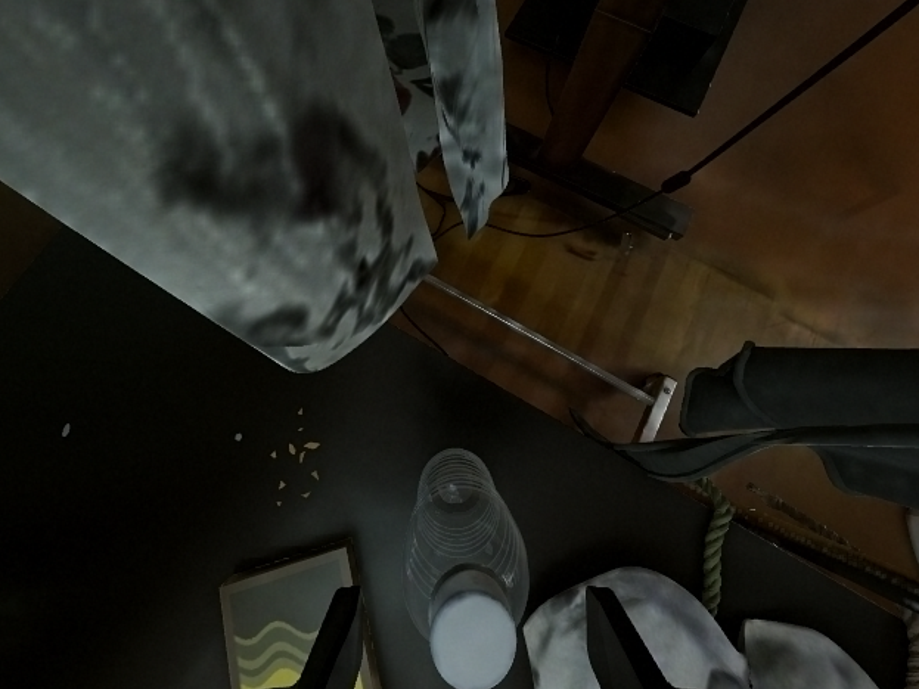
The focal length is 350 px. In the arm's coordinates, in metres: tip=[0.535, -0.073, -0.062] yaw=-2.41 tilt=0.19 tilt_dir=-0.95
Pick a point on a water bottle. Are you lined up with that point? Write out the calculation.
Water bottle: pixel (447, 512)
Where the gripper would land: (467, 552)
Error right in the image ≈ -0.008 m
Error up in the image ≈ 0.009 m
Image right, in the arm's axes = (cos(yaw), sin(yaw)) = (cos(-2.41), sin(-2.41)) = (-0.744, -0.668)
Image up, in the arm's axes = (-sin(yaw), cos(yaw)) = (0.668, -0.744)
Move = error right × image right + error up × image up = -0.008 × (-0.744, -0.668) + 0.009 × (0.668, -0.744) = (0.012, -0.001) m
Target = tip + move = (0.535, -0.073) + (0.012, -0.001) = (0.547, -0.074) m
Distance to move = √(0.012² + (-0.001)²) = 0.012 m
Lined up (within 0.02 m)? 0.012 < 0.02, so yes
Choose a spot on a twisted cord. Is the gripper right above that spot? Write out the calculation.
Twisted cord: pixel (710, 587)
Where the gripper would land: (467, 552)
Error right in the image ≈ 0.211 m
Error up in the image ≈ -0.096 m
Image right, in the arm's axes = (cos(yaw), sin(yaw)) = (cos(-2.41), sin(-2.41)) = (-0.744, -0.668)
Image up, in the arm's axes = (-sin(yaw), cos(yaw)) = (0.668, -0.744)
Move = error right × image right + error up × image up = 0.211 × (-0.744, -0.668) + (-0.096) × (0.668, -0.744) = (-0.221, -0.070) m
Target = tip + move = (0.535, -0.073) + (-0.221, -0.070) = (0.314, -0.143) m
Distance to move = √((-0.221)² + (-0.070)²) = 0.232 m
Lined up (within 0.02 m)? 0.232 ≥ 0.02, so no
